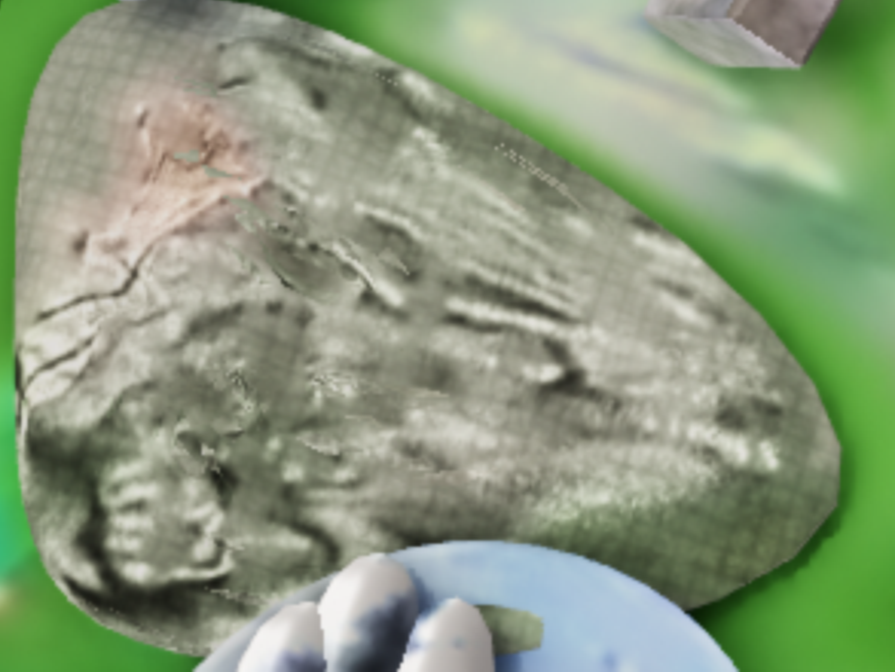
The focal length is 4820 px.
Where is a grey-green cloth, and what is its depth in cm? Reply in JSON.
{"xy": [365, 331], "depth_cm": 141.6}
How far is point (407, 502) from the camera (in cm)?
140.8
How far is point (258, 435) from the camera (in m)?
1.408
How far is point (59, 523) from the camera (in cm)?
141.3
